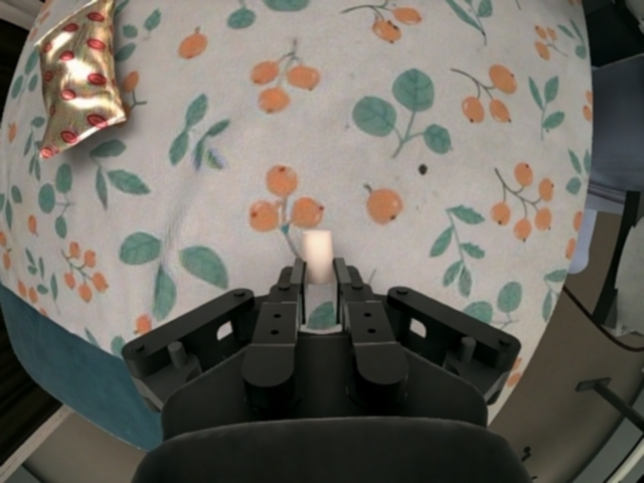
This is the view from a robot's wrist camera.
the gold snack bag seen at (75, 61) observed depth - 0.122 m
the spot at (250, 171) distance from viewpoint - 0.183 m
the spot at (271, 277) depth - 0.198 m
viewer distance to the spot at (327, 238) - 0.147 m
